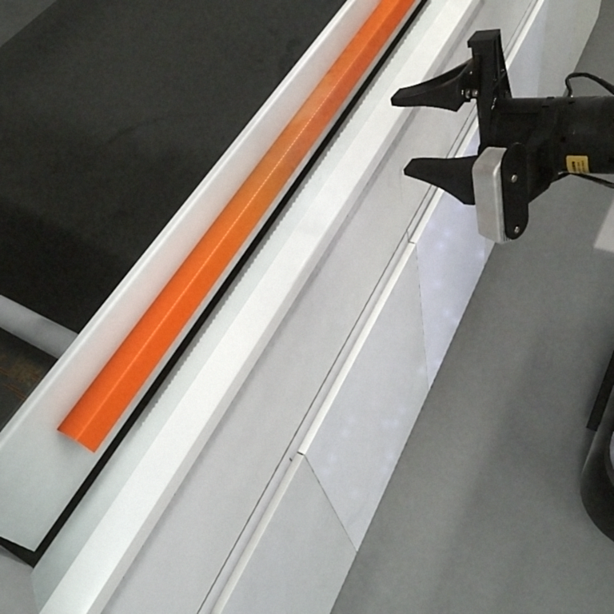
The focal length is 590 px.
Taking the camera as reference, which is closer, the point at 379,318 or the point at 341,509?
the point at 379,318

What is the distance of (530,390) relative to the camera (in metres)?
1.39

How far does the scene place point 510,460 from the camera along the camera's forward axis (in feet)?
4.27

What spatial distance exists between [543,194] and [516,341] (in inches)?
20.37

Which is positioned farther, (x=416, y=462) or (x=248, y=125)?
(x=416, y=462)

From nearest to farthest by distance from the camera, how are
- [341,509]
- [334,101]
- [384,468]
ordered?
[334,101]
[341,509]
[384,468]

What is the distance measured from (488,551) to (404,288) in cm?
62.9

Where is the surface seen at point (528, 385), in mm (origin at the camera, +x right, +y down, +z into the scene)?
(522, 185, 1393)

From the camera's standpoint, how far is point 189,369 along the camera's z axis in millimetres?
556

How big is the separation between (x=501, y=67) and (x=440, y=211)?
52.8cm

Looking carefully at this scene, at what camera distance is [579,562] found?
115.9 centimetres

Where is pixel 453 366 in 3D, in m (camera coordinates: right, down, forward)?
(0.362, 0.147, 1.462)

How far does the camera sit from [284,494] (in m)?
0.73

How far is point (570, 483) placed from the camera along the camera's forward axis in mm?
1248

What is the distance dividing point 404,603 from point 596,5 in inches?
78.17

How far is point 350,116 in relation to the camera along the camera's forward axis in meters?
0.73

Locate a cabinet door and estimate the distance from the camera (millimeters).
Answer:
[290, 531], 791 millimeters

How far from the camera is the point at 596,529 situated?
46.70 inches
